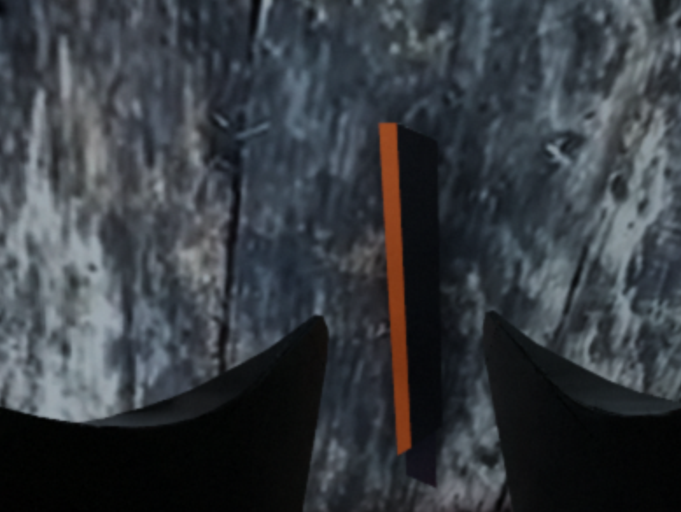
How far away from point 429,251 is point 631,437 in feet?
0.382

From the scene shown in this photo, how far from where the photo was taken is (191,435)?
0.068 metres

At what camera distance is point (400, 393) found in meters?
0.171

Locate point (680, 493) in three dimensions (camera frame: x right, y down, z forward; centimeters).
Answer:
(3.6, 2.6, 3.6)

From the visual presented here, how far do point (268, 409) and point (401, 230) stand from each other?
8.6cm

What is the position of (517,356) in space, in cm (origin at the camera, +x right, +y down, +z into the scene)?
(4.5, 2.7, 9.7)

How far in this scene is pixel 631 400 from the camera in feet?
0.198

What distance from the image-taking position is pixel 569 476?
65 mm

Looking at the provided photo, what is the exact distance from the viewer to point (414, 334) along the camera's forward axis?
0.543 feet

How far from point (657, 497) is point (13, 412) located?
0.217ft

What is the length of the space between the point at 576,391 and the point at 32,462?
0.249ft

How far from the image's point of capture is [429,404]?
0.554ft

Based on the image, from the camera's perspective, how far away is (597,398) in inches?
2.49

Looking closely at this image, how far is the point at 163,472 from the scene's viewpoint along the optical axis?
2.41 inches
